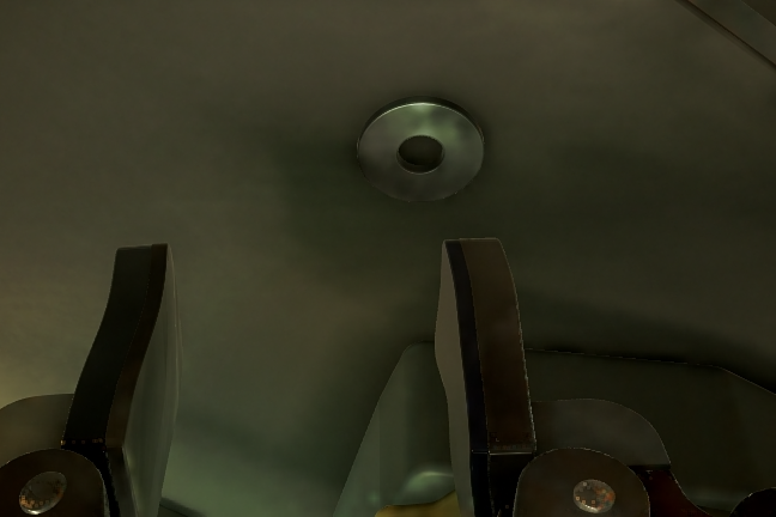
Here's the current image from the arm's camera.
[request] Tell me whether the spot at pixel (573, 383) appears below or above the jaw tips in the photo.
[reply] Below
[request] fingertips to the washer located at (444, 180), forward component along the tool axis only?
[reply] Approximately 2.6 cm
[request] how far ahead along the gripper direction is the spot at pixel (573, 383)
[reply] Approximately 2.3 cm
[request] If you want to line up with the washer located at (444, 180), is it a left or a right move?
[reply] Right
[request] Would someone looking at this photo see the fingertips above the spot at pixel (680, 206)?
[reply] No
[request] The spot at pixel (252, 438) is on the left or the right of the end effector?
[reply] Left
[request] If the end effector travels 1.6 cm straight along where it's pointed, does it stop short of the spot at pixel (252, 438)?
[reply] Yes
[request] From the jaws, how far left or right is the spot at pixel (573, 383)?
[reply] Right: 4.6 cm
